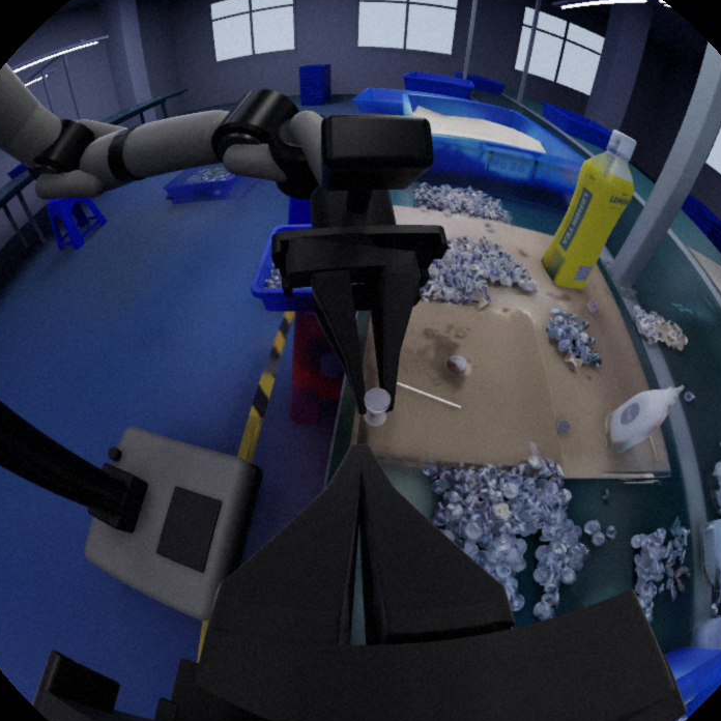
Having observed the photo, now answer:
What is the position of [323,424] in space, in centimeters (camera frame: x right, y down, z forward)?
(-12.5, 21.5, 108.7)

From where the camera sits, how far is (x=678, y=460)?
243 millimetres

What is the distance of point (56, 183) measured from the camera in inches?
8.52

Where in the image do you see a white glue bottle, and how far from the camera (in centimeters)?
[626, 429], 23.1 centimeters

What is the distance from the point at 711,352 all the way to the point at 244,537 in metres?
1.175

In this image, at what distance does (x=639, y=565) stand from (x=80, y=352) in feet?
6.652

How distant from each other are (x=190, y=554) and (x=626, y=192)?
3.524 ft

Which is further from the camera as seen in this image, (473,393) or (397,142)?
(473,393)

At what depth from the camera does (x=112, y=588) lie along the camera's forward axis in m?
0.683

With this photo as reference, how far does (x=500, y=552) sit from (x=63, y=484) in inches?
30.59

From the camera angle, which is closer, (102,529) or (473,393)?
(473,393)

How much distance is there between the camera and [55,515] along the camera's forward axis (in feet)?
2.591

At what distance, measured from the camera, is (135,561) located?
0.608m

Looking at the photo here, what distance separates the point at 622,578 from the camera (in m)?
0.181

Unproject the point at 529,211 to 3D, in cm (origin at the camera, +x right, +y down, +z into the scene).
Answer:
(32.8, -29.2, 53.2)

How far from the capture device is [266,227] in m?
1.803

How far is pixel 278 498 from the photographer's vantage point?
0.932 meters

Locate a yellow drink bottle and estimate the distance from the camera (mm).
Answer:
[584,229], 316 mm
